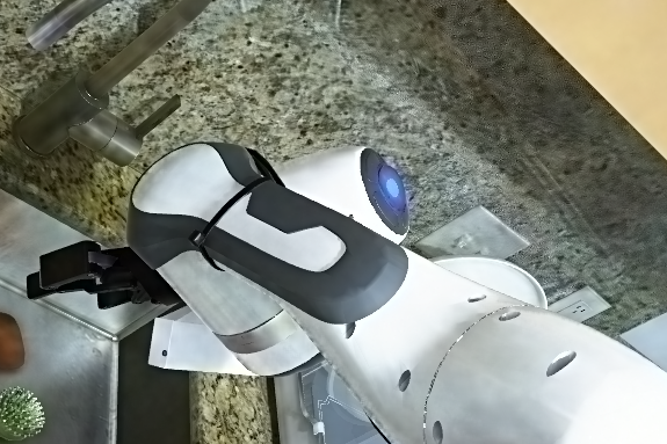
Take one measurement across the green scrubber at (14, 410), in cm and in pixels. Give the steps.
Physical span ≈ 6.0 cm
Edge pixels: (9, 387), (22, 439)
Apparent span = √((22 − 9)² + (439 − 387)²) = 54 px
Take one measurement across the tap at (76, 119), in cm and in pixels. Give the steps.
Physical span ≈ 11.3 cm
Edge pixels: (30, 155), (108, 96)
Apparent span = √((108 − 30)² + (155 − 96)²) = 98 px
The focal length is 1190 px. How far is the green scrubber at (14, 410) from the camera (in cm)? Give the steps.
Depth = focal length × physical span ÷ apparent span = 1190 × 6.0 ÷ 54 = 132.2 cm
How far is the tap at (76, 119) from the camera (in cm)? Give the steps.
Depth = focal length × physical span ÷ apparent span = 1190 × 11.3 ÷ 98 = 137.2 cm
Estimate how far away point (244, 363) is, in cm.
84.0
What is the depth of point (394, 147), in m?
1.49
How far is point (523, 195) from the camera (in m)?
1.58
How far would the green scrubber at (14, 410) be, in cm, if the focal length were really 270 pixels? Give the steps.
Depth = focal length × physical span ÷ apparent span = 270 × 6.0 ÷ 54 = 30.0 cm
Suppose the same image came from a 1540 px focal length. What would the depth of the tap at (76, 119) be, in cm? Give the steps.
Depth = focal length × physical span ÷ apparent span = 1540 × 11.3 ÷ 98 = 177.6 cm
